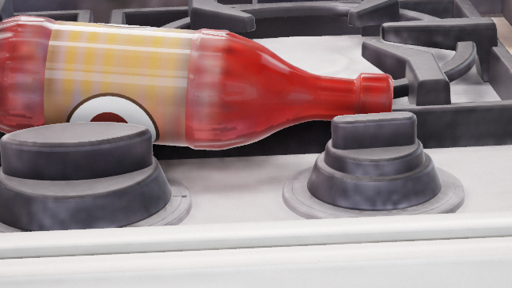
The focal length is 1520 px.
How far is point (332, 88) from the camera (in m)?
0.416
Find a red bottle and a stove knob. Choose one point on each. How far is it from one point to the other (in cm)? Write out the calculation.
Red bottle: at (129, 65), depth ≈ 40.8 cm
Stove knob: at (55, 179), depth ≈ 39.4 cm
Gap in the image plane ≈ 3.5 cm
Depth gap = 40.8 - 39.4 = 1.4 cm
Straight-line distance = sqrt(gap in the image plane^2 + depth gap^2) = sqrt(3.5^2 + 1.4^2) = 3.8 cm
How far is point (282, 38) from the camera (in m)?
0.538
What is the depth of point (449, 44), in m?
0.500
